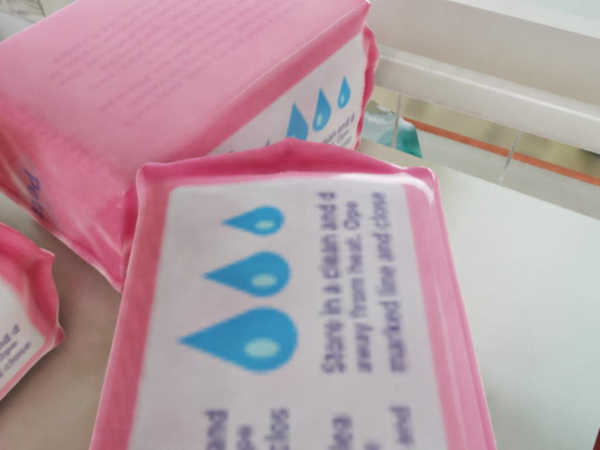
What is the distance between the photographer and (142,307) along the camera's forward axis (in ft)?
0.403

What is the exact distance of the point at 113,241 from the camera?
18.0cm

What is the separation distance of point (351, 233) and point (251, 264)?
24 millimetres

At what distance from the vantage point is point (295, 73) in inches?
8.29

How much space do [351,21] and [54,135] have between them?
11.7cm

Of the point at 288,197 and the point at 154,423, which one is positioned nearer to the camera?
the point at 154,423

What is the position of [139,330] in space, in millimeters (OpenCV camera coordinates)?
(-33, 22, 119)

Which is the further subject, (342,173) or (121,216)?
(121,216)

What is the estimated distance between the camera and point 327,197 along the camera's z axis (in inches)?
5.48

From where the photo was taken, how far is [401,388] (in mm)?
109

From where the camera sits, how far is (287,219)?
13.5cm

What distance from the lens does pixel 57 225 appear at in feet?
0.677

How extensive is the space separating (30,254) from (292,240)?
0.110 m

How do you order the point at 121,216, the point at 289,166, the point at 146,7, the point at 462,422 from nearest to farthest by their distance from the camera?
the point at 462,422 → the point at 289,166 → the point at 121,216 → the point at 146,7

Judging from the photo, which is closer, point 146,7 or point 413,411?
point 413,411

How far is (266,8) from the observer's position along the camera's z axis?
22.3 centimetres

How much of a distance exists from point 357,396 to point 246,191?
57 millimetres

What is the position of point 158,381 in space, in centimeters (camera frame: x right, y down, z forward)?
(-2.7, 3.0, 11.2)

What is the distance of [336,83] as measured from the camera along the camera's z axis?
0.235m

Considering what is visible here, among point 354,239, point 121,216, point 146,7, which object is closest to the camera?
point 354,239

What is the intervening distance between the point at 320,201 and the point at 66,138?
0.302 feet

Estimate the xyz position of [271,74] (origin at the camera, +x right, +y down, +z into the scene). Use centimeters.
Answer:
(-1.0, -5.2, 20.4)
